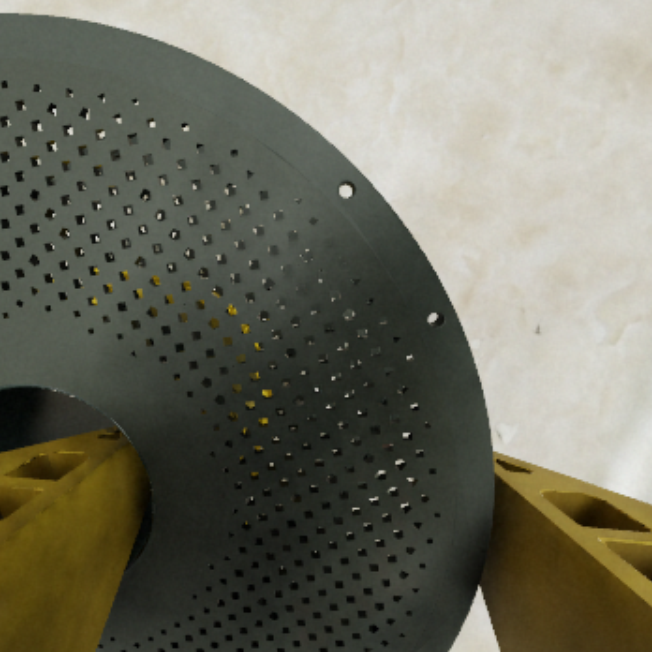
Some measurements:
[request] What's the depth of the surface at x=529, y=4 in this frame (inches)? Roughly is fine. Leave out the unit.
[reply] 10
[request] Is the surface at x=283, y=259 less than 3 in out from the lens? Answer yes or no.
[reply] yes
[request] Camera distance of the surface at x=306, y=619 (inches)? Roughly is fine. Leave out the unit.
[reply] 3
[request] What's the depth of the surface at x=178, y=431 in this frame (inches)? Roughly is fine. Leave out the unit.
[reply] 3
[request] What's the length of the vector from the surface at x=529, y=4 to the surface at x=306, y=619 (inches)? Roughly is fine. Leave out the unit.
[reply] 16
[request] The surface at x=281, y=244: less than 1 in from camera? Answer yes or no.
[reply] no
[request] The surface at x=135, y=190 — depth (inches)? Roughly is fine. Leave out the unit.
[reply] 2
